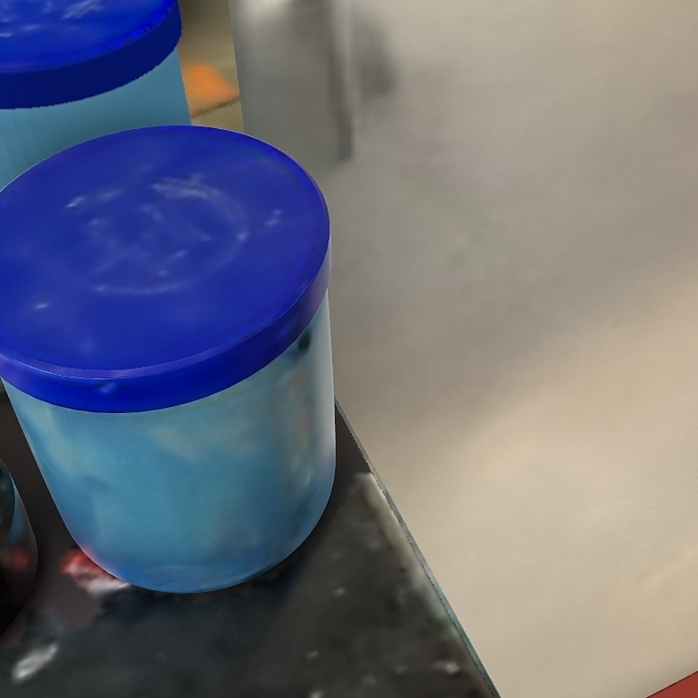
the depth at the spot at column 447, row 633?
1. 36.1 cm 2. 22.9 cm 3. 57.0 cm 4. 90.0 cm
1
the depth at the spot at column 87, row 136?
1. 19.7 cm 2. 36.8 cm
2
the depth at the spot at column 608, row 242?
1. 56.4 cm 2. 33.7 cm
1
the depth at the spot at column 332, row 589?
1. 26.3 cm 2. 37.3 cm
2
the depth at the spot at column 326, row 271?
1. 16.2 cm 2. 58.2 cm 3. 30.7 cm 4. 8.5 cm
3
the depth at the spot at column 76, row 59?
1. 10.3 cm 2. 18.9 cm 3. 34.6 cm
3
